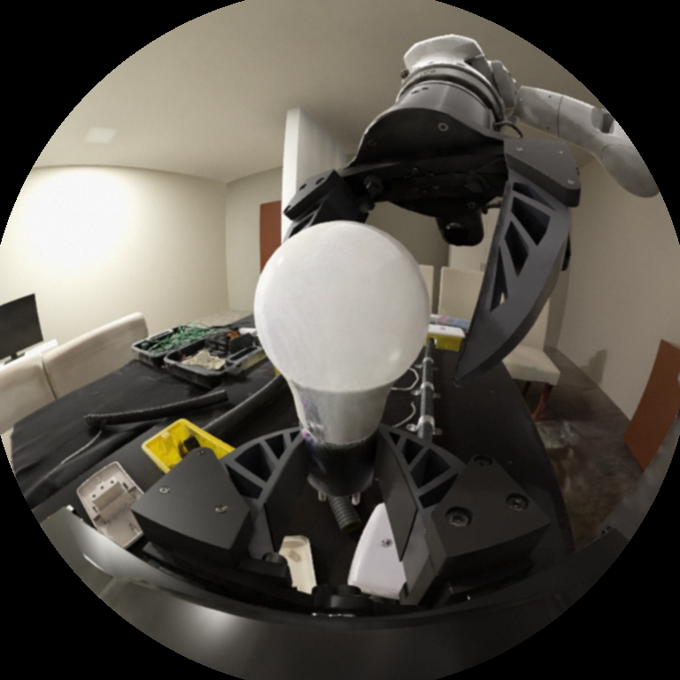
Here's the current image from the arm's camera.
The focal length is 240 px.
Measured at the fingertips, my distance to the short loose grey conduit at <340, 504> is 0.12 metres.
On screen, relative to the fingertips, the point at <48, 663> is lower.
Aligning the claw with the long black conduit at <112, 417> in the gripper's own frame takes 0.38 metres to the left and 0.10 metres down.
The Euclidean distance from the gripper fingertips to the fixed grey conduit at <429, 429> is 0.22 metres.
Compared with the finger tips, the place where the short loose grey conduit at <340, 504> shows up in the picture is lower.
